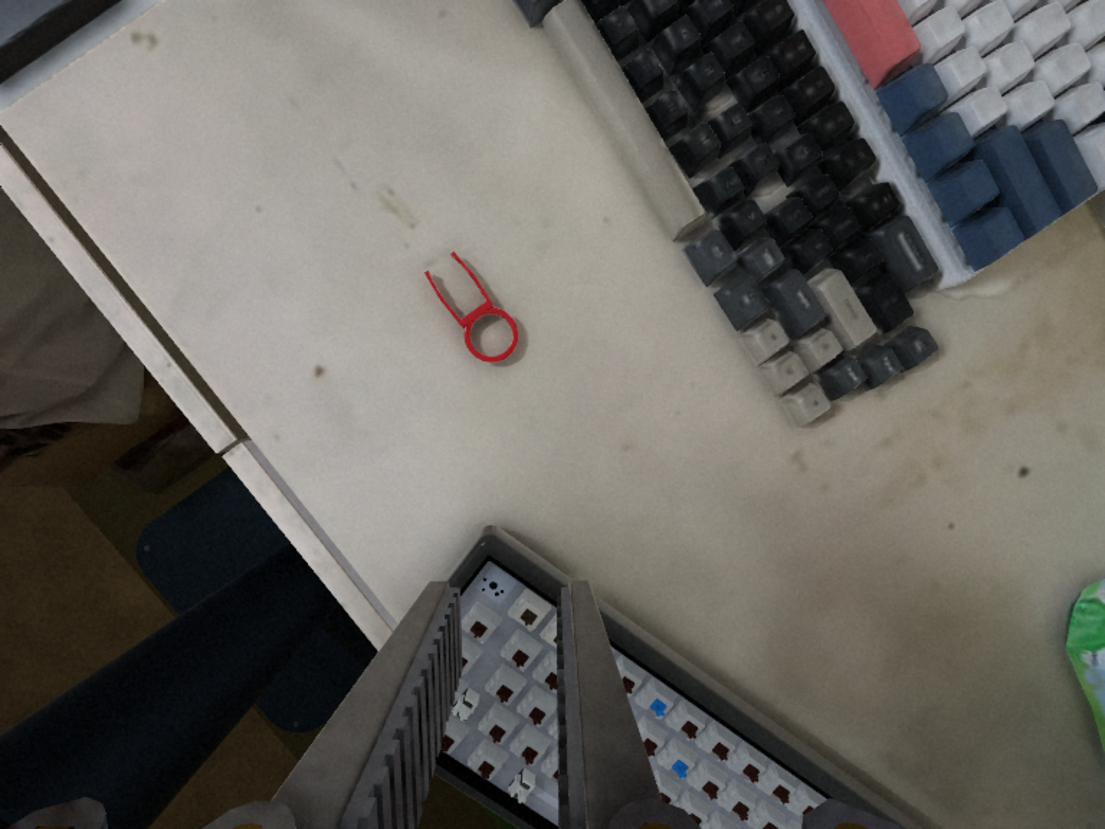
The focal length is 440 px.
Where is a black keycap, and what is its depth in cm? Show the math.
Position in the image: (892, 313)
Endpoints: (869, 280), (896, 327)
Apparent size = √((896 − 869)² + (327 − 280)²) = 54 px
True size ≈ 2.7 cm
Depth = focal length × true size / apparent size = 440 × 2.7 / 54 = 22.0 cm
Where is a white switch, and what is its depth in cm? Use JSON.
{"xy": [528, 616], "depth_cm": 19.9}
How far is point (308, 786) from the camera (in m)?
0.05
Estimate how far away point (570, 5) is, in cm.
19.8
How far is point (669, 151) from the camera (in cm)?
20.5
